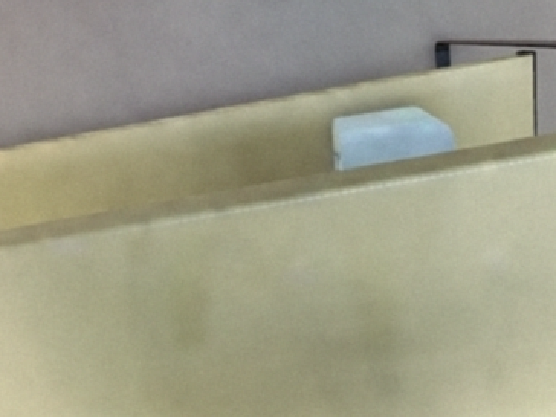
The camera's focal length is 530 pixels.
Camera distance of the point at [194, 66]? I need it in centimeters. Around 42.6 cm.
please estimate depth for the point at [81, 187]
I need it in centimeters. About 28.7 cm.
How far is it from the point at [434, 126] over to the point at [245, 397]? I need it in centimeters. Around 14.1 cm.
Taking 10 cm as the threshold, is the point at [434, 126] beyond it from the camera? yes
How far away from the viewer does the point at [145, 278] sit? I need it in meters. Maybe 0.106 m.
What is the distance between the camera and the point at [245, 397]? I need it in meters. That's 0.115 m.
